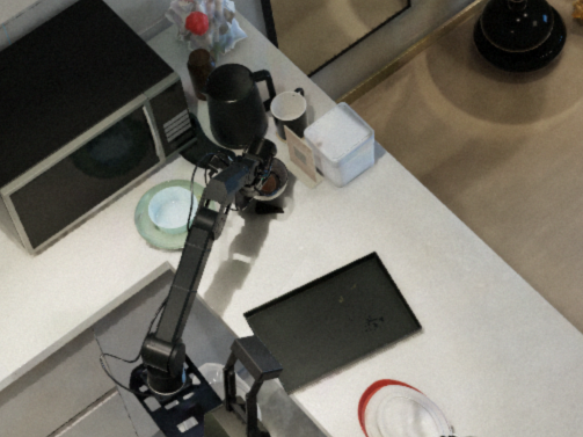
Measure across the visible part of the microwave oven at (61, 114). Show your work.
True size ≈ 43.8 cm
Opposite edges: (12, 44), (117, 194)
Size in pixels = √((117 - 12)² + (194 - 44)²) = 183 px
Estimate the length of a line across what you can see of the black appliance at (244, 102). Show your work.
True size ≈ 17.3 cm
Opposite edges: (208, 114), (275, 94)
Size in pixels = √((275 - 208)² + (114 - 94)²) = 70 px
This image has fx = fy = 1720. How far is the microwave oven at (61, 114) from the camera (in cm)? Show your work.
Depth = focal length × true size / size in pixels = 1720 × 43.8 / 183 = 411.7 cm
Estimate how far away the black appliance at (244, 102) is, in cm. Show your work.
Depth = focal length × true size / size in pixels = 1720 × 17.3 / 70 = 425.1 cm
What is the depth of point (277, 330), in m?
4.041
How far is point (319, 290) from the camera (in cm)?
409.2
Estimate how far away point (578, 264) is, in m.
5.077
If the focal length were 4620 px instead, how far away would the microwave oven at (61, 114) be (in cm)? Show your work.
Depth = focal length × true size / size in pixels = 4620 × 43.8 / 183 = 1105.8 cm
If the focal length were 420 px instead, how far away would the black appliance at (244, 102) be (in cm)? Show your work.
Depth = focal length × true size / size in pixels = 420 × 17.3 / 70 = 103.8 cm
